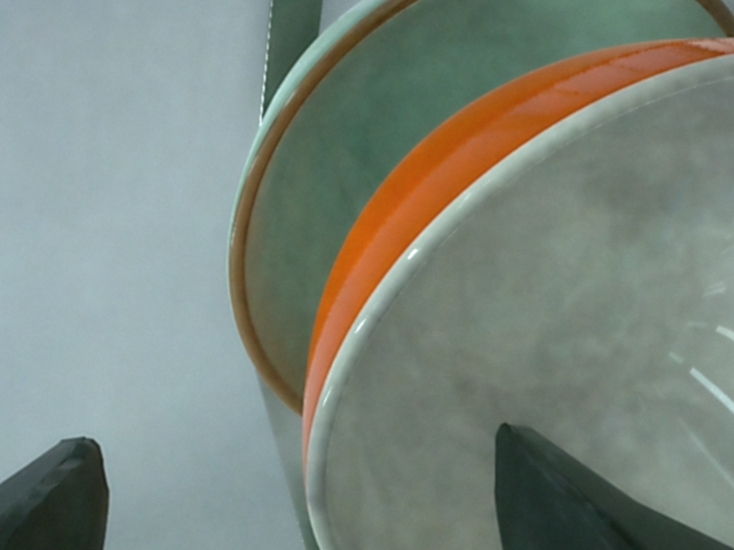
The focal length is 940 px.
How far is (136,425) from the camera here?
1.193ft

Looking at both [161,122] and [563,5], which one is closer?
[563,5]

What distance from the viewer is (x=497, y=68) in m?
0.24

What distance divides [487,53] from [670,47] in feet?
0.35

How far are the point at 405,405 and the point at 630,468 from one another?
52mm

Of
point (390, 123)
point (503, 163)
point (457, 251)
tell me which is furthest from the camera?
point (390, 123)

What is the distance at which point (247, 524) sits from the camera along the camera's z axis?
41.4 cm

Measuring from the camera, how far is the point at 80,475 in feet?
0.42

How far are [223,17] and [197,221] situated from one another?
71 mm

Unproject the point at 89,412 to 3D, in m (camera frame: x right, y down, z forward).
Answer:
(-0.106, 0.052, 0.354)

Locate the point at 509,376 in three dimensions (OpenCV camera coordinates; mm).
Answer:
(30, 22, 203)

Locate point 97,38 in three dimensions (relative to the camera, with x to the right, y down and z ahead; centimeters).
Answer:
(-7.9, -6.9, 27.3)

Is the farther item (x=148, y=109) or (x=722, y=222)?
(x=148, y=109)

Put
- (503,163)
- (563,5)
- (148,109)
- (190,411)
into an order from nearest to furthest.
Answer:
(503,163) → (563,5) → (148,109) → (190,411)

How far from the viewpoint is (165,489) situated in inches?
15.29

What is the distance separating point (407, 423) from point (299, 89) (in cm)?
7.0

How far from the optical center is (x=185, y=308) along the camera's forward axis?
13.27 inches

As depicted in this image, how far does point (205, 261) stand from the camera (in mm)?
327

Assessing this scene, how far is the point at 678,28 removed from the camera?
0.653 ft

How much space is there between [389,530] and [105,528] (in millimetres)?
54

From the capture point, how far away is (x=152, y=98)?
0.29 metres

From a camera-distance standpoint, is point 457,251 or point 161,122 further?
point 161,122

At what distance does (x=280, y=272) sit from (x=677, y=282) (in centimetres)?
8.6
